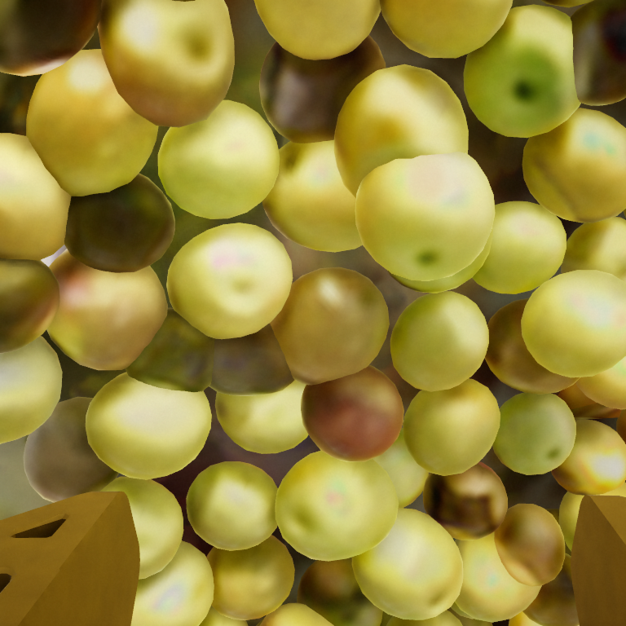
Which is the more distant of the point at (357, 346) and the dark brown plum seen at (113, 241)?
the point at (357, 346)
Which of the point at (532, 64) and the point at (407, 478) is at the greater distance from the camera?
the point at (407, 478)
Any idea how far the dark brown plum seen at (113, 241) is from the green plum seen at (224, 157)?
1.5 inches
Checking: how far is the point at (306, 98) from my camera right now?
8.1 inches
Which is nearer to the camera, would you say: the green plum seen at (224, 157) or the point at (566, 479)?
the green plum seen at (224, 157)
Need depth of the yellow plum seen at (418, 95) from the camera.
7.3 inches
